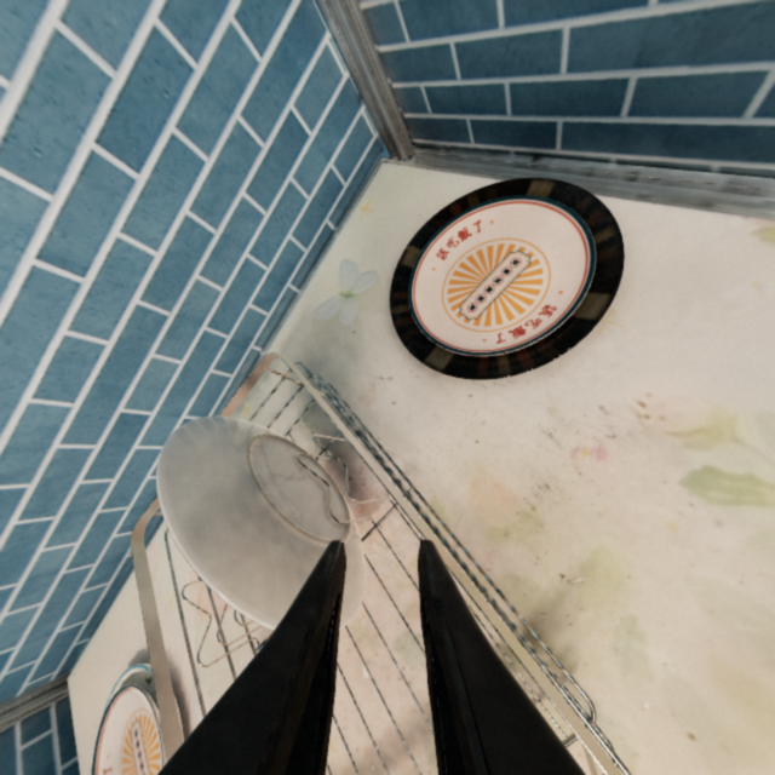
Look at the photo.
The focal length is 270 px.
EE vertical move in image to aim at the dark rimmed plate @ x=614, y=246: up
the white plate @ x=484, y=306 axial distance ahead of gripper: 244 mm
fingertip-to-point at x=733, y=280 displacement: right by 279 mm, up by 85 mm, forward by 175 mm
side shift to align with the white plate @ x=484, y=306: right by 105 mm
fingertip approach offset of the dark rimmed plate @ x=614, y=246: 208 mm
claw tip to the point at x=722, y=213 distance: 380 mm
tool tip to the point at x=573, y=481 along axis: 129 mm
